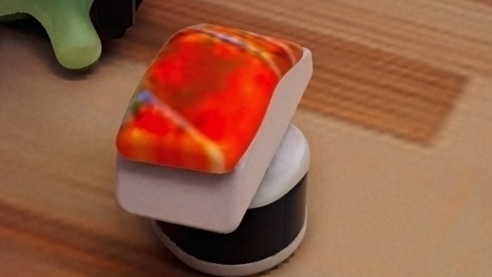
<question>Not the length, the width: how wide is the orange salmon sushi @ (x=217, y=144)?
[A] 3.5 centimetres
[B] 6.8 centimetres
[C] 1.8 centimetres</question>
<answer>A</answer>
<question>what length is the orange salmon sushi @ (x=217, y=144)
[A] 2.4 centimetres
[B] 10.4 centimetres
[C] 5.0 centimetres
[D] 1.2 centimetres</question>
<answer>C</answer>
